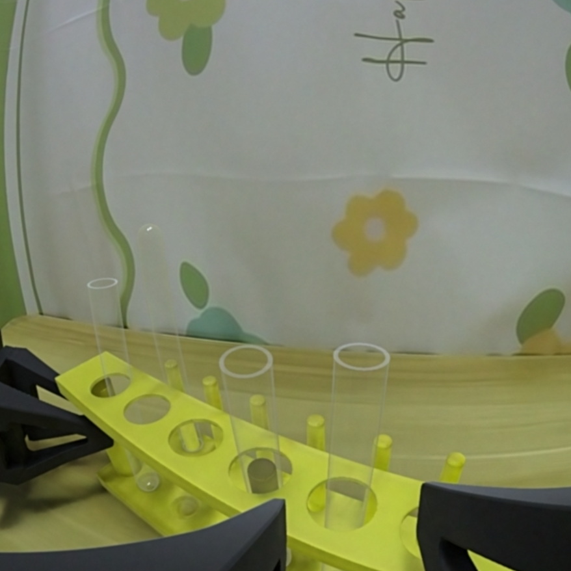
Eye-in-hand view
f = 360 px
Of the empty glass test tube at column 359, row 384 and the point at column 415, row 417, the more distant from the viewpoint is the point at column 415, row 417.
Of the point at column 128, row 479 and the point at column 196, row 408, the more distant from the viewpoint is the point at column 128, row 479.
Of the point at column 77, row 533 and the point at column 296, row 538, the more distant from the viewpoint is the point at column 77, row 533.
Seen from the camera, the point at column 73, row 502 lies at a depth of 7.1 inches.
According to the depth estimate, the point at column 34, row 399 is 6.2 inches from the camera.
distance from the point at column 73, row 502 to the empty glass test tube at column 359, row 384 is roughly 8.8 inches
